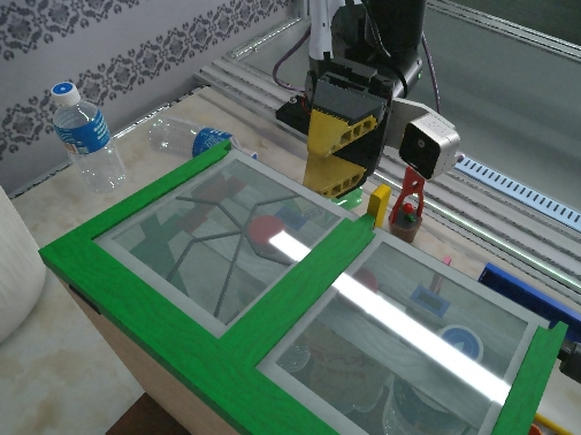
### Not the length, the width: how wide is the clear plastic bottle at <96, 157>?
roughly 2.5 inches

### In this picture, how far from the camera is the clear plastic bottle at <96, 157>?
roughly 26.0 inches

### What is the distance between the camera and the green-framed box at <135, 317>?
roughly 10.4 inches

